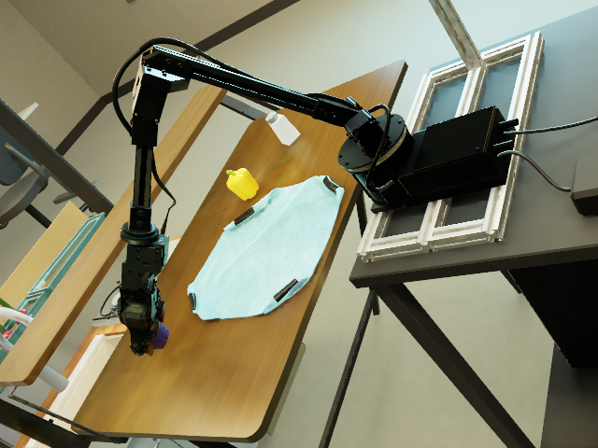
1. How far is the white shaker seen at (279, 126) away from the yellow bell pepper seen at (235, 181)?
Approximately 6.3 inches.
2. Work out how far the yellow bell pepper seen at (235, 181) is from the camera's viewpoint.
46.5 inches or so.
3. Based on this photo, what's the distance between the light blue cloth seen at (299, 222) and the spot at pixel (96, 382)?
17.6 inches
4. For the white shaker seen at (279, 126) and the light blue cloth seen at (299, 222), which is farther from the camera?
The white shaker lies farther out.
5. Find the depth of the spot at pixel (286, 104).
About 29.3 inches from the camera.
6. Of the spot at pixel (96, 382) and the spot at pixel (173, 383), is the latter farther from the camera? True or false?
False
